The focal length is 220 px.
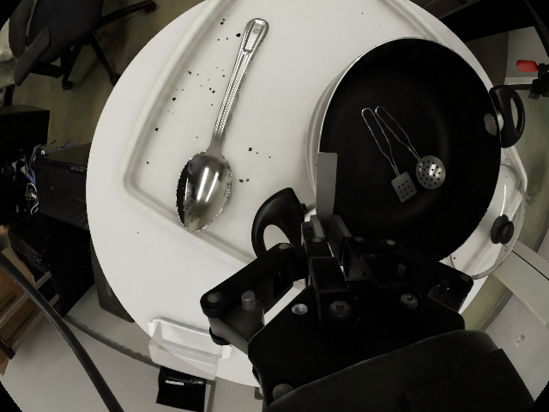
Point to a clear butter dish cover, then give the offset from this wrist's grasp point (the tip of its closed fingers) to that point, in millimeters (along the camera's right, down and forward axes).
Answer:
(173,346), offset (-221, 242, 162)

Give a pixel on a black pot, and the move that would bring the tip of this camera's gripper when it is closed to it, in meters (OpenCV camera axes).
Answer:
(437, 102), offset (0.193, -0.160, 0.067)

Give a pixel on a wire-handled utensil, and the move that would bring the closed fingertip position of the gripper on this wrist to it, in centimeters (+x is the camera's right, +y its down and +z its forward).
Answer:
(435, 170), offset (20.1, -6.8, 10.4)

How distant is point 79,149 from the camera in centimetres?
64.0

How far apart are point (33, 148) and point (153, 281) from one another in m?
1.16

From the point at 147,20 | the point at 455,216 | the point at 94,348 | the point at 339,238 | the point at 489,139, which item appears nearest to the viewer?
the point at 339,238

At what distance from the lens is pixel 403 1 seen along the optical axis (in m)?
0.17

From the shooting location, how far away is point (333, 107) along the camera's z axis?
24.8 centimetres

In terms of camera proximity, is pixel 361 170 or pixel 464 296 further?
pixel 361 170

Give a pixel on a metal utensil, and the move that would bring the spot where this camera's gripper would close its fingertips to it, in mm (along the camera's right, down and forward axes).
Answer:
[327,166], offset (0, -43, -18)

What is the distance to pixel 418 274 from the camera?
9.3cm

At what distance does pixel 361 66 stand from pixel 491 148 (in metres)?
0.20

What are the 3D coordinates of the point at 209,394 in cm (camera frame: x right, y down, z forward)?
(-28.3, 82.2, 70.8)

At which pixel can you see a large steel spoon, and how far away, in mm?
(198, 208), 278 mm

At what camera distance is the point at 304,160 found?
27.5 cm

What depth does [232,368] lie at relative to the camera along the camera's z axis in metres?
0.44

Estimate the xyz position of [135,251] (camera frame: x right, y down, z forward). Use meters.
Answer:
(-0.237, 0.076, 0.325)

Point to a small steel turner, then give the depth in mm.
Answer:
[399, 180], 278 mm

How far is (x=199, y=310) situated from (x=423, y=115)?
1.600 feet

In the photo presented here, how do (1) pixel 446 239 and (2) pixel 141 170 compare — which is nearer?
(1) pixel 446 239

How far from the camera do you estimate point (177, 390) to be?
0.66 meters

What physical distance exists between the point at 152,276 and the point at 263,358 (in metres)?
0.37

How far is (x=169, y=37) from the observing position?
0.712ft
